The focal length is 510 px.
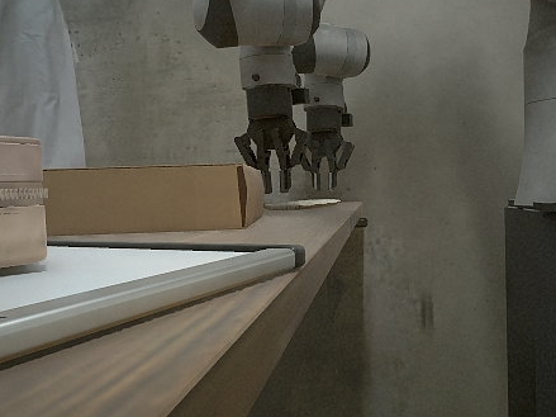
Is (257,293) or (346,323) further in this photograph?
(346,323)

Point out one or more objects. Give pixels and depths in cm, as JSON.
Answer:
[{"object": "brown cardboard box", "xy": [108, 195], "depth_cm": 49.3}]

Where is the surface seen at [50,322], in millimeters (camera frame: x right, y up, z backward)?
(-54, -27, -123)

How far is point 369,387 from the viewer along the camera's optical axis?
126.2 cm

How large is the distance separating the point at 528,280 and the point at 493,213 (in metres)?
0.559

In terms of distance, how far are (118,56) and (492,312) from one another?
3.793ft

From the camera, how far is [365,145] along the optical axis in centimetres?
124.4

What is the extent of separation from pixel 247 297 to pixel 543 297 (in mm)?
585

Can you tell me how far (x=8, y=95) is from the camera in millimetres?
1140

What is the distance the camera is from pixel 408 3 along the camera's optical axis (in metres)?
1.211

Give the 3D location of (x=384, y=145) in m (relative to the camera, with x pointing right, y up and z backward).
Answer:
(0.260, 0.155, -1.234)

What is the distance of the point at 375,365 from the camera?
125.6 centimetres

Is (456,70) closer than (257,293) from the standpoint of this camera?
No

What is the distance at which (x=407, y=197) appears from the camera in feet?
4.023

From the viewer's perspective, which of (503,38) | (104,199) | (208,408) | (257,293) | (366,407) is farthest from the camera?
(366,407)

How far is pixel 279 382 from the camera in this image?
4.300 feet

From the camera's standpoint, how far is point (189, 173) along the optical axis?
48.9 centimetres

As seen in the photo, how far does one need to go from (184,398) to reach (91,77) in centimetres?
143.9
